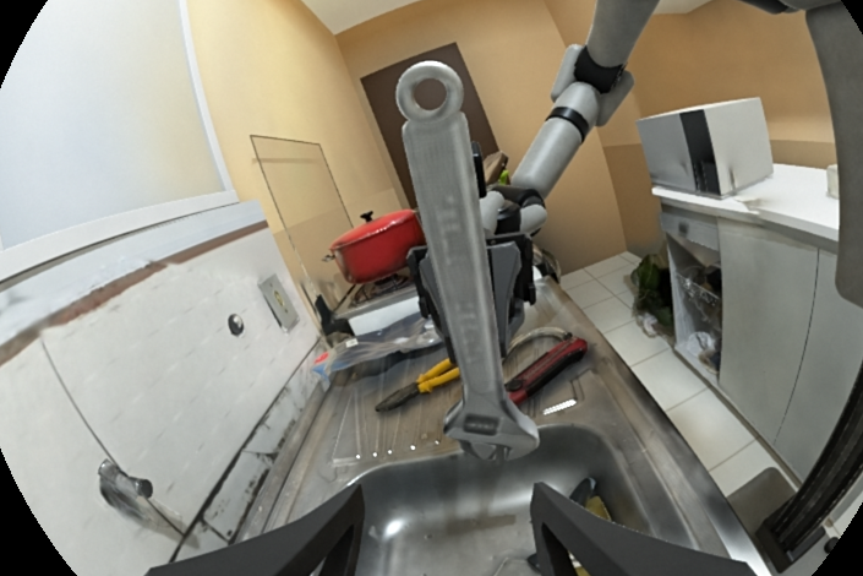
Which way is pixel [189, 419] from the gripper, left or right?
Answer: Left.
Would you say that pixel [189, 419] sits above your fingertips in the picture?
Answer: Yes.
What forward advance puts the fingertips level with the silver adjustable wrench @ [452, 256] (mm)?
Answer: 78 mm.
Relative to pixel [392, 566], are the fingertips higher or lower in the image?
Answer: Higher.
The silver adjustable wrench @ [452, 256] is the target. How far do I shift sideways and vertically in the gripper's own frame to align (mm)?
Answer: Right: 3 mm, up: 76 mm.
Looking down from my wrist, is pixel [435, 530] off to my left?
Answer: Yes.
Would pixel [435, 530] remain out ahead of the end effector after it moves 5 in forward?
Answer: Yes.
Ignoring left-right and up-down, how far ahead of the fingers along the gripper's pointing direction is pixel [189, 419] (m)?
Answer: 0.225 m.
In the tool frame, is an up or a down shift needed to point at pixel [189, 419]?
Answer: Down.
